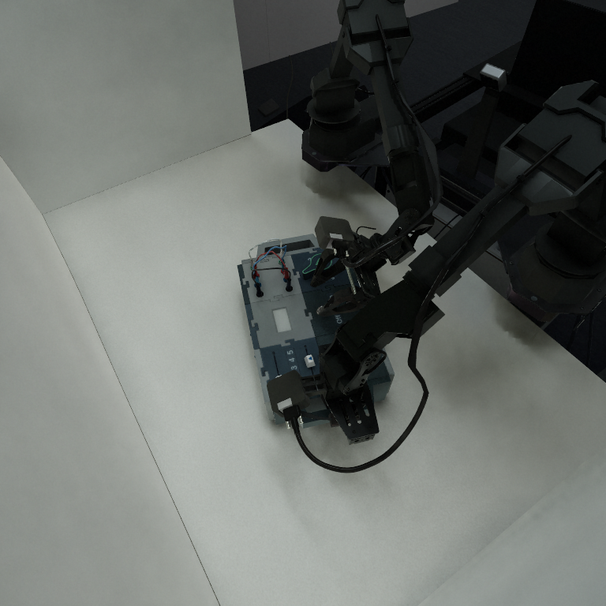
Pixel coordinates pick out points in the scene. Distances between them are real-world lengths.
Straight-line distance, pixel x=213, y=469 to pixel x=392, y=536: 30 cm.
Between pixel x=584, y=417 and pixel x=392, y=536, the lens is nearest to pixel x=392, y=536.
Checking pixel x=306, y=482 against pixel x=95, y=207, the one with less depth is pixel x=306, y=482.
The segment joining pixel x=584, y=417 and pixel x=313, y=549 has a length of 51 cm.
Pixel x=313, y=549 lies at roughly 65 cm from the camera.
